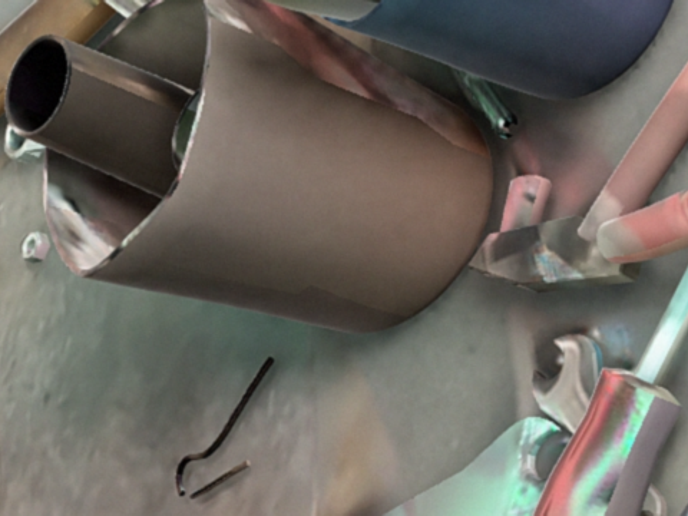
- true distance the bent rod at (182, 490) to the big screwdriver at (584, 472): 25 centimetres.
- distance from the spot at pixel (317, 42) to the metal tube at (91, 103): 8 centimetres.
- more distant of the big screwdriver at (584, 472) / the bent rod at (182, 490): The bent rod.
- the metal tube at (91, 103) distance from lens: 108 centimetres.
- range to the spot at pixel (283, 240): 108 centimetres.
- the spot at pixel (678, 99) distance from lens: 105 centimetres.
